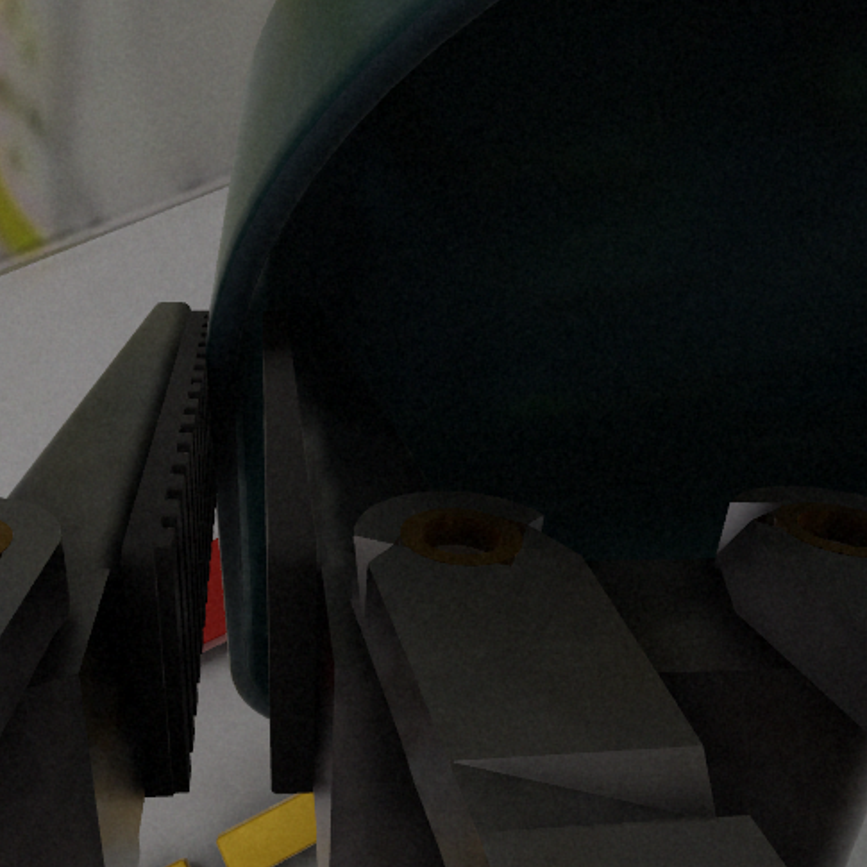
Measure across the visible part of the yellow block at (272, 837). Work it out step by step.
Physical size ≈ 1.3 cm
Endpoints: (259, 812), (284, 859)
Size in pixels = √((284 - 259)² + (859 - 812)²) = 53 px
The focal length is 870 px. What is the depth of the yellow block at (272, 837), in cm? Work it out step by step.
Distance = focal length × physical size / size in pixels = 870 × 1.3 / 53 = 21.3 cm
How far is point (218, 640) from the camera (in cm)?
25.7
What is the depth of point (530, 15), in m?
0.121
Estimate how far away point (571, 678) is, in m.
0.033
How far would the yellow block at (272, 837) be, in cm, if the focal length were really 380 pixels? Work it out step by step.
Distance = focal length × physical size / size in pixels = 380 × 1.3 / 53 = 9.3 cm
